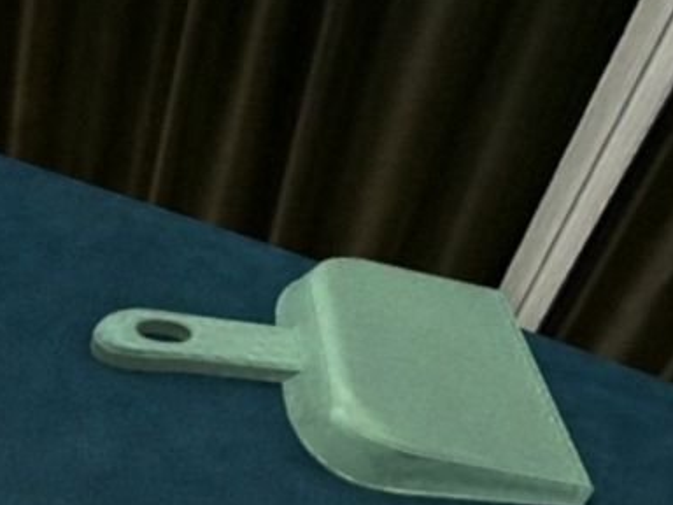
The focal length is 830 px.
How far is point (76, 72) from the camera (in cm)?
55.3
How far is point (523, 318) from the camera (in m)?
0.63
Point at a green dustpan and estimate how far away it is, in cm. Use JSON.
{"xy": [381, 407], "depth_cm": 33.9}
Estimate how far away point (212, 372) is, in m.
0.34
